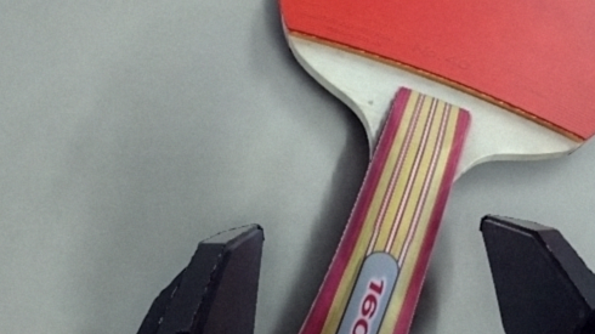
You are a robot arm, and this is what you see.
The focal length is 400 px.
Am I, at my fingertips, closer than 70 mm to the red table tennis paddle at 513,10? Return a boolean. False
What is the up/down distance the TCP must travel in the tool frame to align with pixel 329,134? 17 mm up.
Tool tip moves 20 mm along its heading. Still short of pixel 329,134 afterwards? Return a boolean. True
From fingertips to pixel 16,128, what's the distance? 161 mm.
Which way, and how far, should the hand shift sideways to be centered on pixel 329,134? 11 mm to the left.
